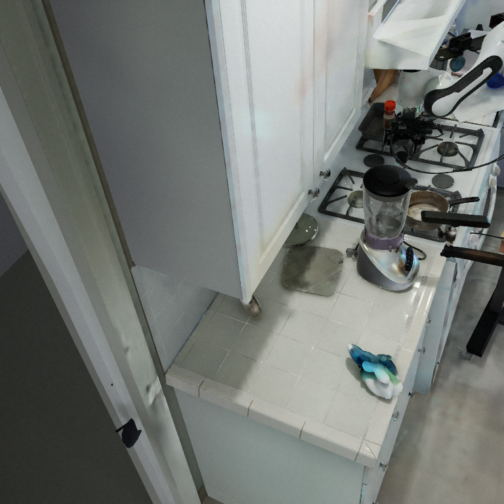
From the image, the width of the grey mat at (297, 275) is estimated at 0.19 metres.
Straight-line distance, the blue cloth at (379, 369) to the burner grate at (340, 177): 0.92 metres.
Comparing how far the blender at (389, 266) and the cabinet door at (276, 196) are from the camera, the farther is the blender.
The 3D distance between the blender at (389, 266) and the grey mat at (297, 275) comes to 0.30 metres.
